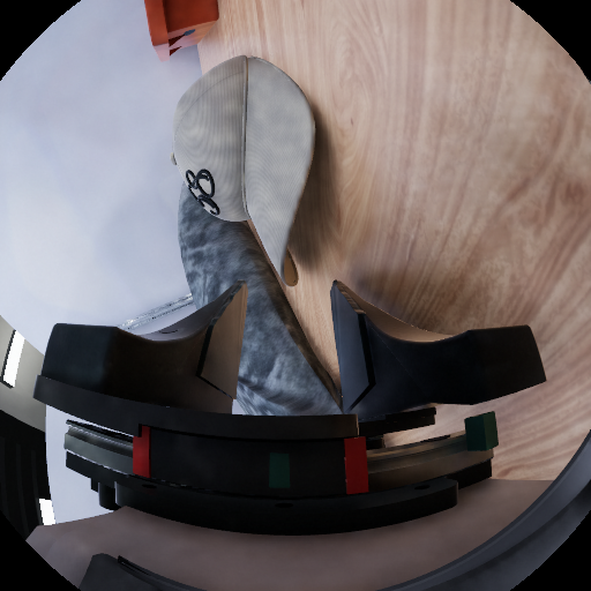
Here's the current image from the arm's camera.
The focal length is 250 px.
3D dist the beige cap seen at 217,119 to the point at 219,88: 1 in
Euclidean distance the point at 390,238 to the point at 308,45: 4 in
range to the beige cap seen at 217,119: 5 in
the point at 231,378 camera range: 4 in
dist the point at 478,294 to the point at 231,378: 4 in
